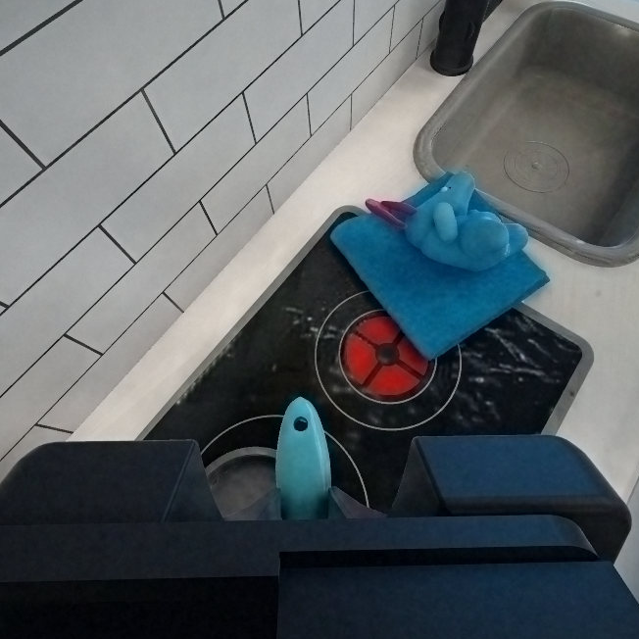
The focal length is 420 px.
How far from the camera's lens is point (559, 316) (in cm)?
27.7

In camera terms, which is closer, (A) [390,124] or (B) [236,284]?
(B) [236,284]

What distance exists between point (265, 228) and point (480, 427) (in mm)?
196

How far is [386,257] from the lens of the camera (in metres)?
0.284

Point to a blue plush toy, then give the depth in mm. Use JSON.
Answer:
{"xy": [470, 249], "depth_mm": 244}

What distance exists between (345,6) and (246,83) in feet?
0.285

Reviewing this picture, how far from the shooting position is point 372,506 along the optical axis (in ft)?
0.788

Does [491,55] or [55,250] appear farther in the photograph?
[491,55]

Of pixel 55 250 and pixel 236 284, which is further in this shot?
pixel 236 284

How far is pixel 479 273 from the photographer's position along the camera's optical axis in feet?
0.905

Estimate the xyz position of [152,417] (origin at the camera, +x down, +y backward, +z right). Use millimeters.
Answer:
(60, -267, -105)

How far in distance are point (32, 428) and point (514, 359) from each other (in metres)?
0.281

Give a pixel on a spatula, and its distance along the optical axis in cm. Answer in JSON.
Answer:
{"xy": [302, 471], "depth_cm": 15.4}

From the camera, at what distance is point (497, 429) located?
0.251m

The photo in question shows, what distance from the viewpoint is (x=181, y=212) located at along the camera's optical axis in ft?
0.744

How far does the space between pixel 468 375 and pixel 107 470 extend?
9.66 inches

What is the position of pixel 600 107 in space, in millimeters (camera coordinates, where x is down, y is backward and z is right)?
(-212, -413, 279)

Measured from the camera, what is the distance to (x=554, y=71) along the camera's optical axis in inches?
16.51

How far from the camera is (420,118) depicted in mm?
339
